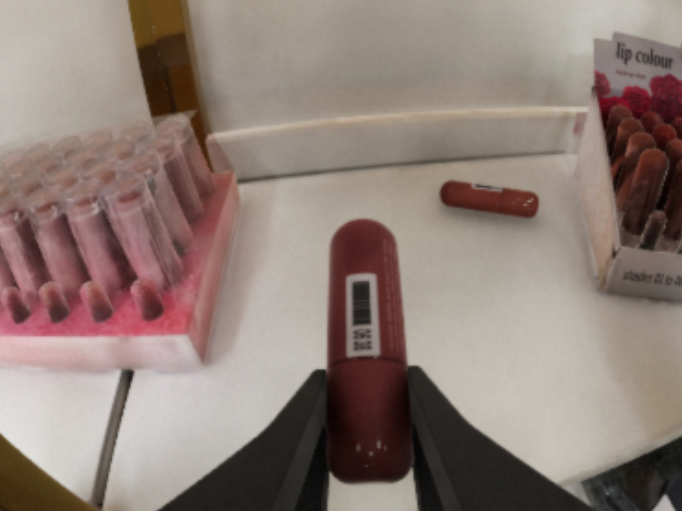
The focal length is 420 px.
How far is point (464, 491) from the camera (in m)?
0.048
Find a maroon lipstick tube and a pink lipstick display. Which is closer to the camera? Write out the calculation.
Maroon lipstick tube: at (357, 355), depth ≈ 9.9 cm
Pink lipstick display: at (10, 293), depth ≈ 18.2 cm
Compare the depths: 9.9 < 18.2
Closer to the camera: maroon lipstick tube
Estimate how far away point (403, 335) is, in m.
0.109
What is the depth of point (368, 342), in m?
0.101
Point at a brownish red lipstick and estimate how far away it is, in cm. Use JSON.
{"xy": [655, 166], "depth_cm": 22.7}
